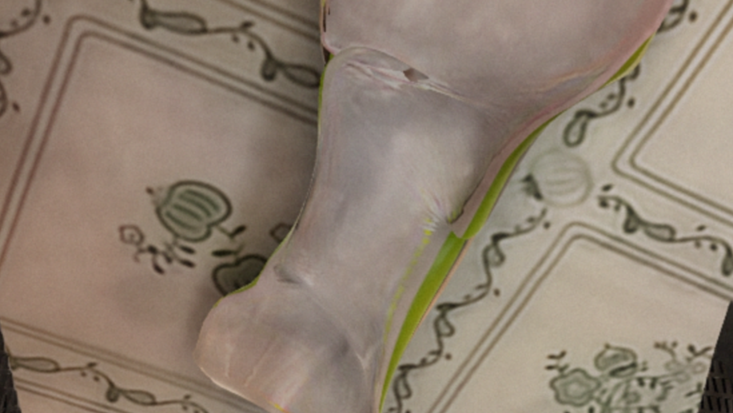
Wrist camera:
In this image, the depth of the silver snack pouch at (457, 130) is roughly sixteen centimetres.
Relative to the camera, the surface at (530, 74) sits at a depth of fifteen centimetres.
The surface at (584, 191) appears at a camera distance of twenty centimetres.
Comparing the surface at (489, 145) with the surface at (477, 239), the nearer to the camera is the surface at (489, 145).
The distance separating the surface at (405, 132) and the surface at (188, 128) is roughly four centimetres.
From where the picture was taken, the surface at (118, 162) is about nineteen centimetres away.
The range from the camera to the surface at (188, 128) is nineteen centimetres.
